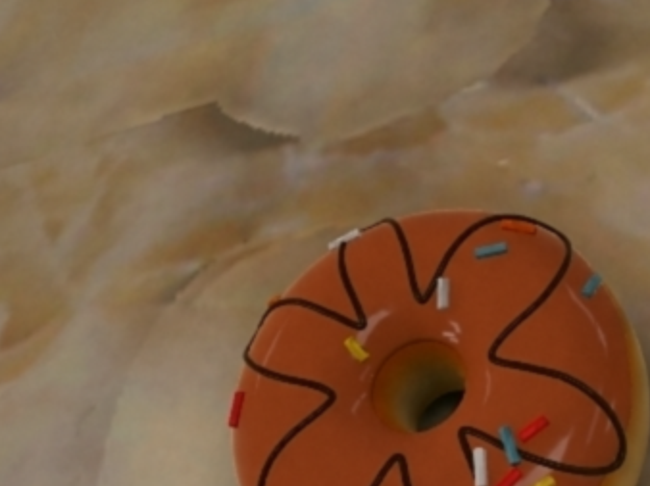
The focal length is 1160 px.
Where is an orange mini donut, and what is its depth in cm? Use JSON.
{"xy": [445, 294], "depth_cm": 14.7}
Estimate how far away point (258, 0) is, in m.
0.216
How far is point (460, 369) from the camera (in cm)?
15.0
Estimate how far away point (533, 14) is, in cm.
19.5
